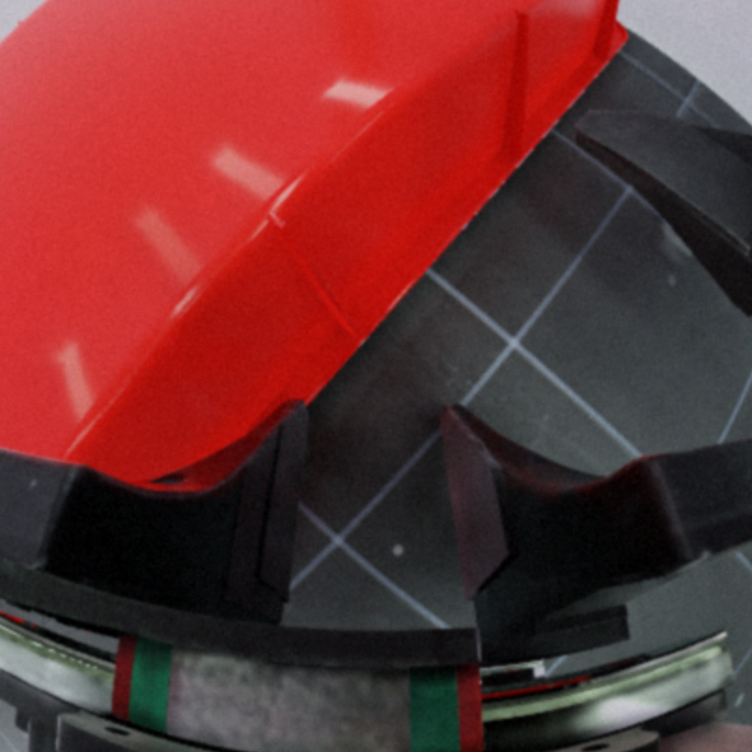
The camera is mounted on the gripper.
fingertips—the point at column 555, row 400 distance? Answer in centimeters. Leave out the unit.
7.5
Please estimate how far the point at column 168, row 168 lies ahead of the gripper tips along its pointing axis. Answer in centimeters. Leave out the unit.
2.3
What is the lateral distance, with direction, from the gripper tips to the point at column 168, row 168? Answer in centimeters. Leave out the unit. Count right as positive.
-5.6
